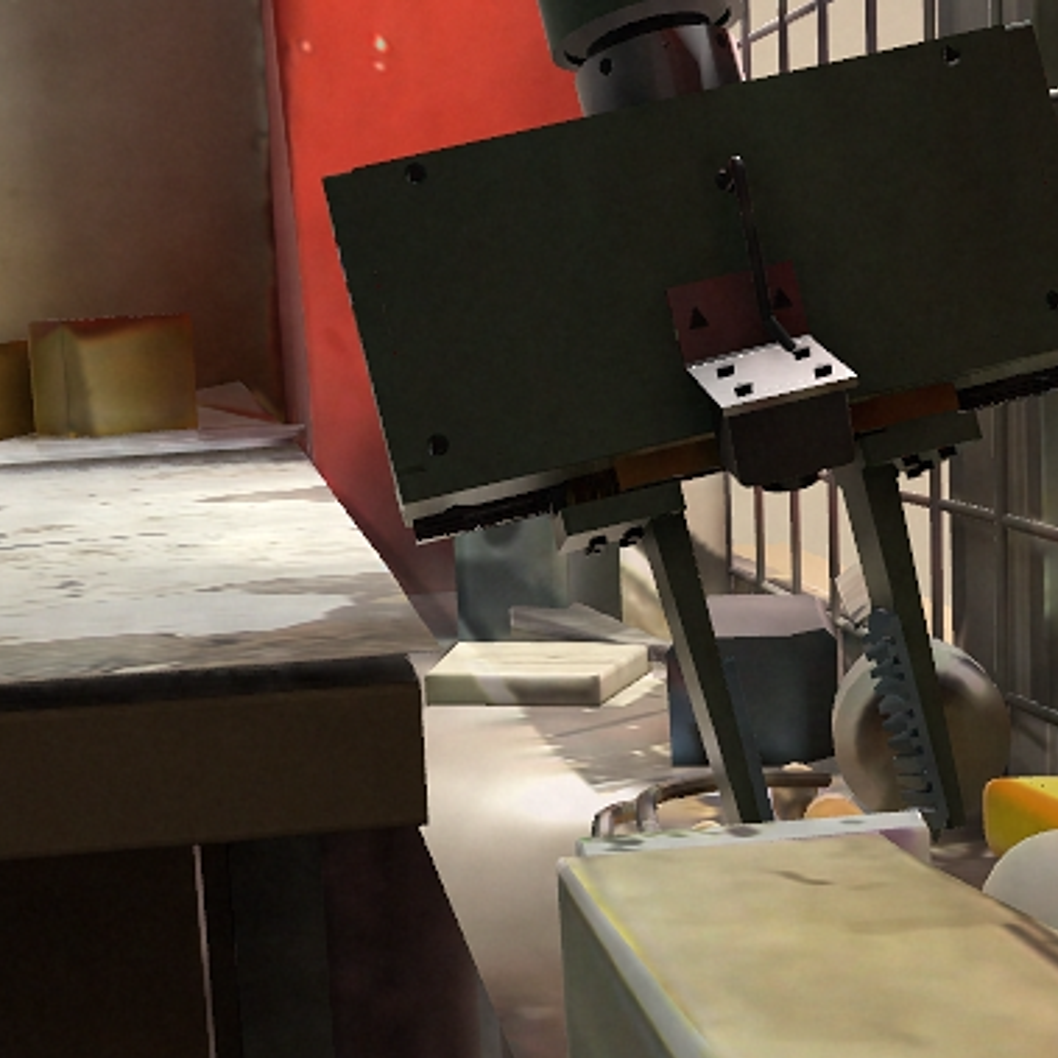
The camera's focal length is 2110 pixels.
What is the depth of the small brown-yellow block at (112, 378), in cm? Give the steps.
True size ≈ 5.9 cm
Endpoints: (108, 318), (116, 434)
Apparent size = √((116 - 108)² + (434 - 318)²) = 116 px
Distance from the camera = focal length · true size / apparent size = 2110 · 5.9 / 116 = 107.3 cm
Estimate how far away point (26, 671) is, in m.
0.416
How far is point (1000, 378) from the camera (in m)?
0.471
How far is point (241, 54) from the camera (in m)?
1.290
